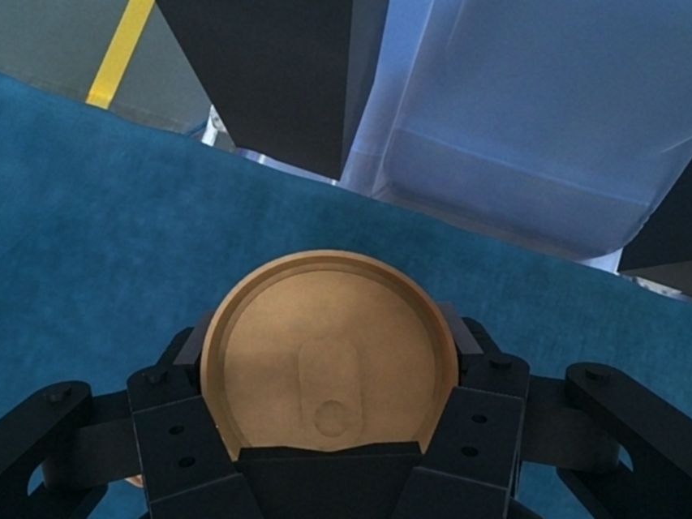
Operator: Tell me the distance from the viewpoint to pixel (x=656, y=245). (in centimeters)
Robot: 58.2 cm
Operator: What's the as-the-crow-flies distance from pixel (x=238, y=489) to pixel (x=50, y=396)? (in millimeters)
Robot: 57 mm
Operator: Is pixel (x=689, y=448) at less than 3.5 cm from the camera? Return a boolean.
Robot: false
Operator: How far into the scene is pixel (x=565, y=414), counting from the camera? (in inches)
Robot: 4.1 in
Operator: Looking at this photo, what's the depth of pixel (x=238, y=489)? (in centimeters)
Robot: 6.6 cm
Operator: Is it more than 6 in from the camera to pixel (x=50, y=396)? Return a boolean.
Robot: false
